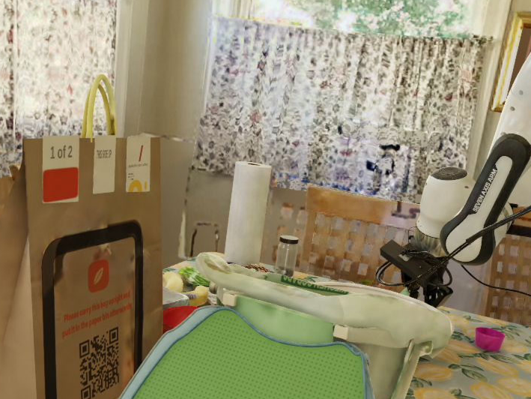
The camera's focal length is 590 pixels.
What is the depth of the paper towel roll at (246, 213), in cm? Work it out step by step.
True span ≈ 9.7 cm
Edge pixels: (229, 211), (264, 216)
Apparent span = sqrt((264 - 229)^2 + (216 - 211)^2) = 35 px
Distance = focal length * true span / apparent span = 590 * 9.7 / 35 = 163.5 cm
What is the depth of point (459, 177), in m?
1.133
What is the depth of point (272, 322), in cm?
62.8
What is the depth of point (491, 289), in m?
2.198
